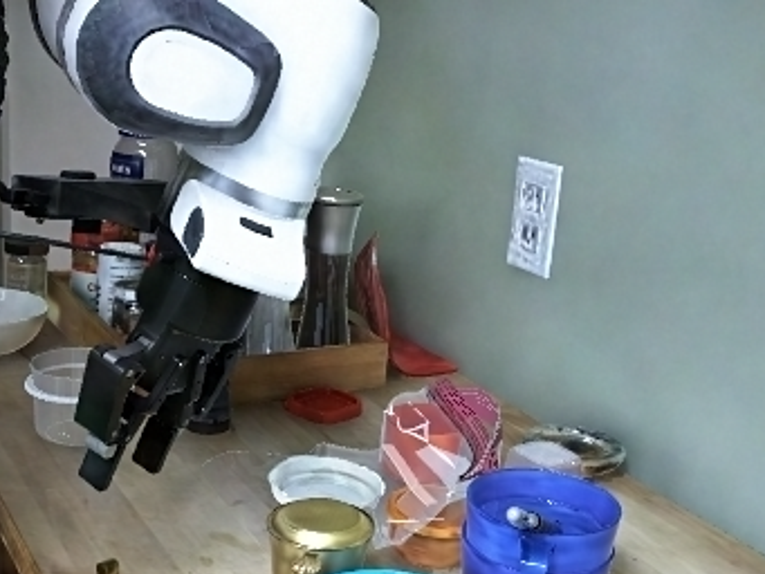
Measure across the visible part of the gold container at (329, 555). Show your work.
True size ~ 6.3 cm
Endpoints: (271, 560), (365, 553)
Size in the image = sqrt((365 - 271)**2 + (560 - 553)**2) = 94 px
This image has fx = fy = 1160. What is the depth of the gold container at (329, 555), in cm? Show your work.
Depth = focal length * true size / size in the image = 1160 * 6.3 / 94 = 77.7 cm
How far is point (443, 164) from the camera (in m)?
1.304
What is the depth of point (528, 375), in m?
1.201
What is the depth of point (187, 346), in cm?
75.0
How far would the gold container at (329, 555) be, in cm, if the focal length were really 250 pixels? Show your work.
Depth = focal length * true size / size in the image = 250 * 6.3 / 94 = 16.8 cm
